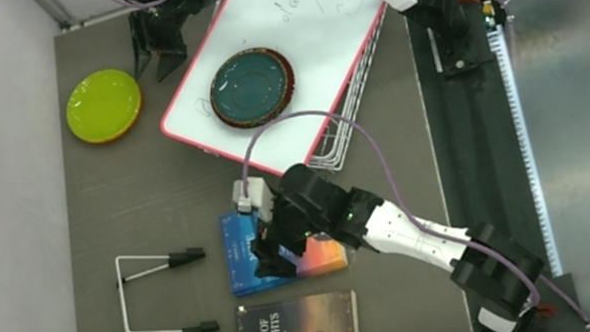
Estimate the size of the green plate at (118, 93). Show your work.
Real span ≈ 15.1 cm
Edge pixels: (75, 133), (131, 77)
Span in the image = √((131 - 75)² + (133 - 77)²) = 79 px
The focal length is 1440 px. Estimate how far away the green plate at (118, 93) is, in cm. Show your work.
Distance = focal length · real span / span in the image = 1440 · 15.1 / 79 = 275.2 cm
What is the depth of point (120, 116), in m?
2.75
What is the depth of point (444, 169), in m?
2.55
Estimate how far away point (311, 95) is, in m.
2.52
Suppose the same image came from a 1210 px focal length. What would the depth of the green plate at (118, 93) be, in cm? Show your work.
Distance = focal length · real span / span in the image = 1210 · 15.1 / 79 = 231.3 cm
